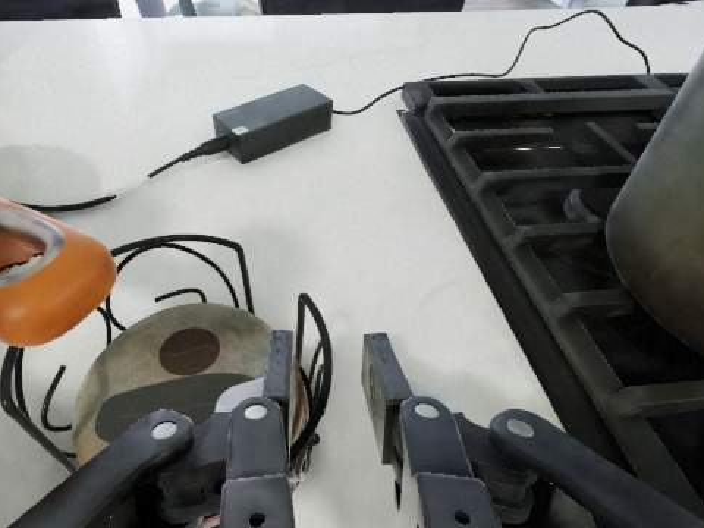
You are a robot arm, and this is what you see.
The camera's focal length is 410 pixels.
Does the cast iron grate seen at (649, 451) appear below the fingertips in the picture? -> yep
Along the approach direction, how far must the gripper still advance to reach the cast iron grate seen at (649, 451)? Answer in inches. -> about 1.0in
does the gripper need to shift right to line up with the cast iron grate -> yep
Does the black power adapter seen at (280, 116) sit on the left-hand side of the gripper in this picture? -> yep
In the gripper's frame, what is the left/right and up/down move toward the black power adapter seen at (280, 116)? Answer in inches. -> left by 1.1in; up by 3.1in
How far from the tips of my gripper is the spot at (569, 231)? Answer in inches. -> about 8.5in
